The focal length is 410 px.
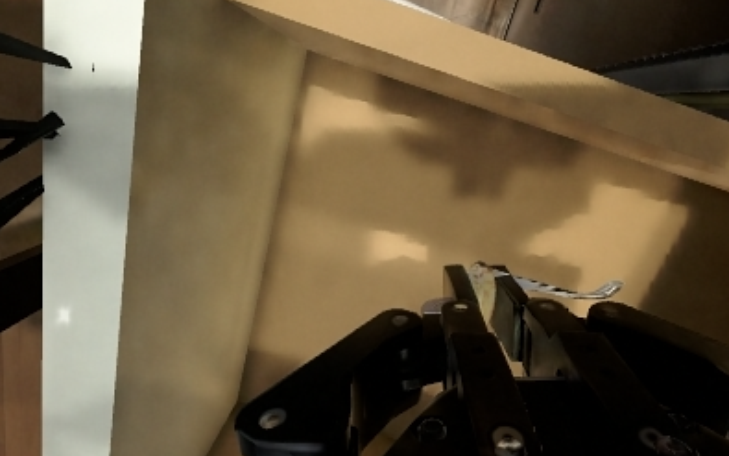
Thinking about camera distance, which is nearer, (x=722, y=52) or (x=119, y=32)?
(x=119, y=32)

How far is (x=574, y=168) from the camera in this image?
0.703 ft

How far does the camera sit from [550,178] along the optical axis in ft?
0.712

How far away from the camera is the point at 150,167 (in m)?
0.102

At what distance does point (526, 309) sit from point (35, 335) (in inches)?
56.10

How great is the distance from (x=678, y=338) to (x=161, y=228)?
0.456 feet

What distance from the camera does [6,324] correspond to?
24.73 inches

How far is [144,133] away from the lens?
0.318 feet

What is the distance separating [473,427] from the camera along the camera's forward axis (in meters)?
0.069

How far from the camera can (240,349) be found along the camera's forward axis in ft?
0.809

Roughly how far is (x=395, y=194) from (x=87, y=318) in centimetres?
15.4

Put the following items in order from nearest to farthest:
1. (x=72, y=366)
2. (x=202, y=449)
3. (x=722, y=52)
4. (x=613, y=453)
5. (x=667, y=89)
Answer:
(x=613, y=453) → (x=72, y=366) → (x=722, y=52) → (x=202, y=449) → (x=667, y=89)

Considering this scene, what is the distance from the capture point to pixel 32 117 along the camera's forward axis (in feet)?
3.295

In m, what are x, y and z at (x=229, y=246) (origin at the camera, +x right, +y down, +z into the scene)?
(-0.054, 0.009, 0.175)

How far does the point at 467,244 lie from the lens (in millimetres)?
232

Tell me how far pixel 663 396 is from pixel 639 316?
22 mm

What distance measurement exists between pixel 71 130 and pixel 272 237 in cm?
15.0

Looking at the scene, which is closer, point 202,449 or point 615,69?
point 202,449

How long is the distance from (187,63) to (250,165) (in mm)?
68

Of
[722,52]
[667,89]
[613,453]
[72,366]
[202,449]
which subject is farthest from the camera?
[667,89]

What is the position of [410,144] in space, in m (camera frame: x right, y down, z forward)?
(0.026, -0.043, 0.220)

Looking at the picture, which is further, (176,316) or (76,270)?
(176,316)

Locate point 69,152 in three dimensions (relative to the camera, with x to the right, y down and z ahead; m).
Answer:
(-0.062, -0.015, 0.096)
